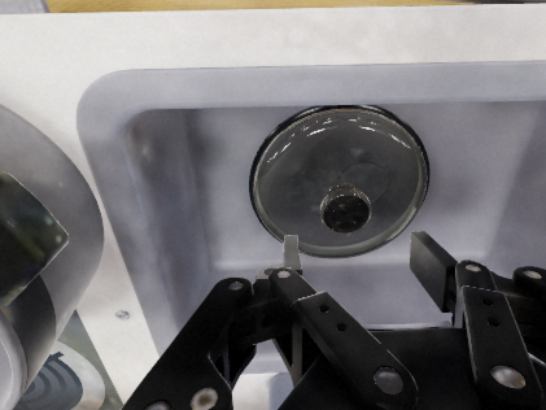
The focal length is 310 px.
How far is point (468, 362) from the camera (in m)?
0.076
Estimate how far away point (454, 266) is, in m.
0.126
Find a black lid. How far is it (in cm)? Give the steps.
Position in the image: (330, 162)
Opposite edges: (249, 182), (428, 182)
Size in pixels = 428 − 249 = 179 px
Actual size ≈ 11.6 cm
Distance = focal length × actual size ÷ size in pixels = 310 × 11.6 ÷ 179 = 20.1 cm
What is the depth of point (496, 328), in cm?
8.1
